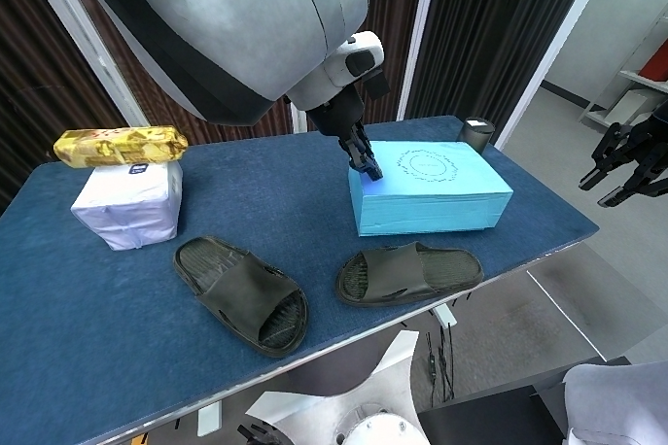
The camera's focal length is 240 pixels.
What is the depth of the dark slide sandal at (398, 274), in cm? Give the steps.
Actual size: about 26.9 cm
Endpoints: (334, 285), (479, 261)
Size in the image = sqrt((479 - 334)^2 + (285 - 261)^2) = 147 px
Depth = focal length * actual size / size in the image = 240 * 26.9 / 147 = 43.9 cm
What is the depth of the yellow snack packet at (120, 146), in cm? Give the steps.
Actual size: about 6.5 cm
Endpoints: (119, 128), (121, 165)
Size in the image = sqrt((121 - 119)^2 + (165 - 128)^2) = 37 px
Depth = focal length * actual size / size in the image = 240 * 6.5 / 37 = 42.2 cm
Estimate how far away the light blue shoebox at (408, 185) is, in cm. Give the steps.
Actual size: about 30.2 cm
Endpoints: (350, 189), (504, 181)
Size in the image = sqrt((504 - 350)^2 + (189 - 181)^2) = 154 px
Depth = focal length * actual size / size in the image = 240 * 30.2 / 154 = 47.1 cm
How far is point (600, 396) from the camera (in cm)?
29.3
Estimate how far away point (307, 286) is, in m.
0.422
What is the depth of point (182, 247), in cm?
41.8
